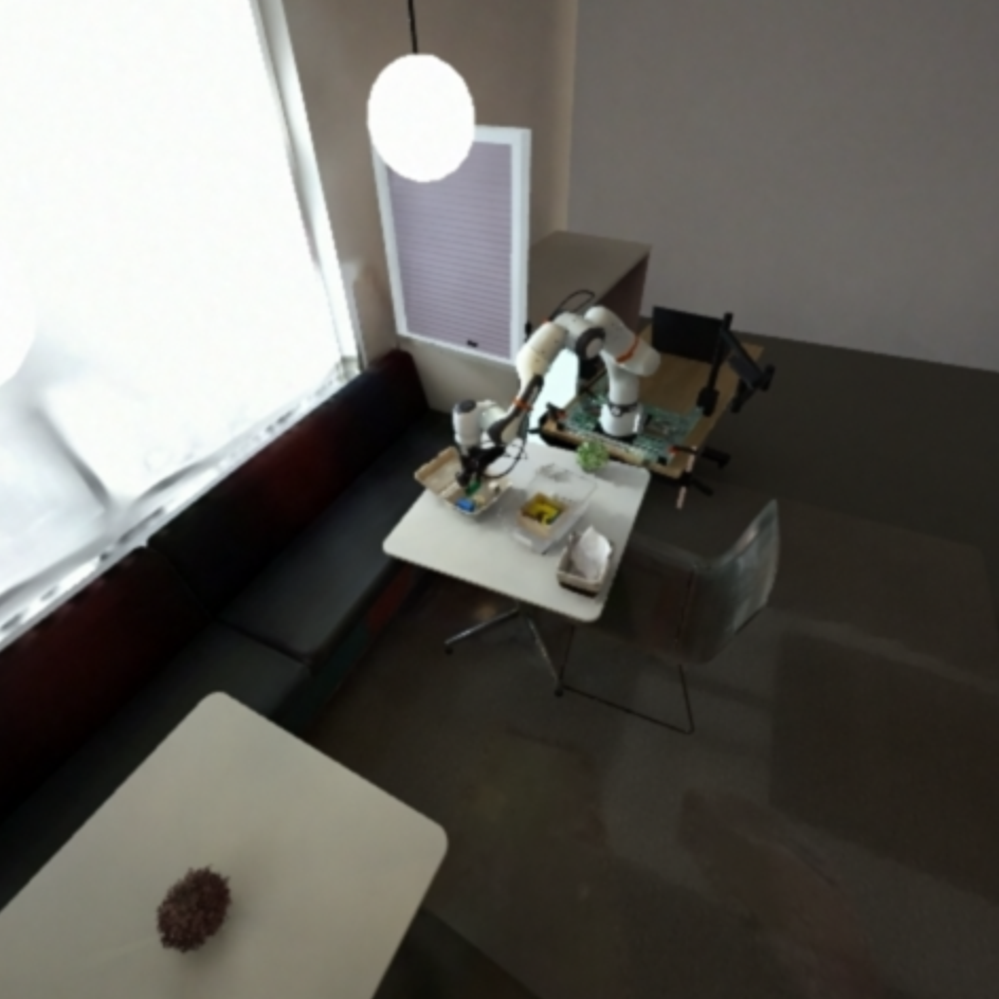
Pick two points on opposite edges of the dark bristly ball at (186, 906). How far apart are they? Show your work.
Real size ≈ 11.7 cm
Endpoints: (167, 897), (221, 924)
Apparent size = √((221 - 167)² + (924 - 897)²) = 60 px
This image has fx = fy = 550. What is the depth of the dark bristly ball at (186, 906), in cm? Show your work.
Depth = focal length · real size / apparent size = 550 · 11.7 / 60 = 107.2 cm
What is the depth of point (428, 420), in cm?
291.7
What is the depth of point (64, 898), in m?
1.160
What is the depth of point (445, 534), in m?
1.917
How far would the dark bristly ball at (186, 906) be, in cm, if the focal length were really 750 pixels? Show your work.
Depth = focal length · real size / apparent size = 750 · 11.7 / 60 = 146.2 cm
